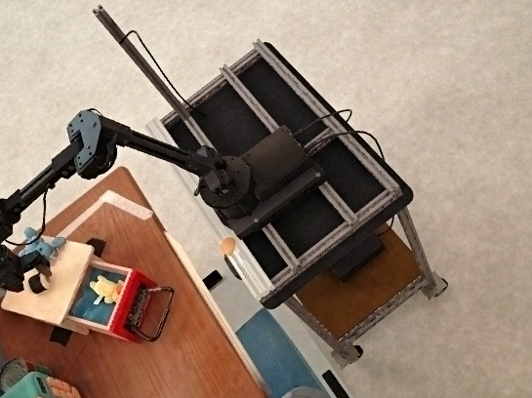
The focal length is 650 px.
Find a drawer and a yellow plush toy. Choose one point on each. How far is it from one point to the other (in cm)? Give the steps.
Drawer: at (132, 289), depth: about 116.1 cm
Yellow plush toy: at (110, 289), depth: about 117.7 cm
Offset in the image plane: about 4.2 cm
Depth offset = 117.7 - 116.1 = 1.6 cm
Total distance = sqrt(offset in the image plane^2 + depth offset^2) = sqrt(4.2^2 + 1.6^2) = 4.5 cm
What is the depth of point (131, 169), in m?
2.250
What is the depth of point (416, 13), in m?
2.161
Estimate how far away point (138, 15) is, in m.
2.646
